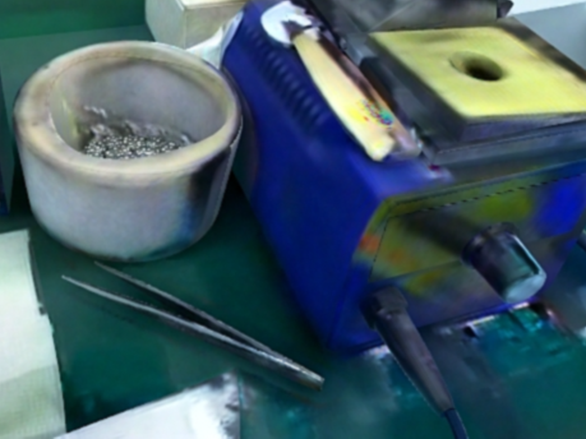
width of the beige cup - 9.6 cm
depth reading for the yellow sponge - 24.8 cm
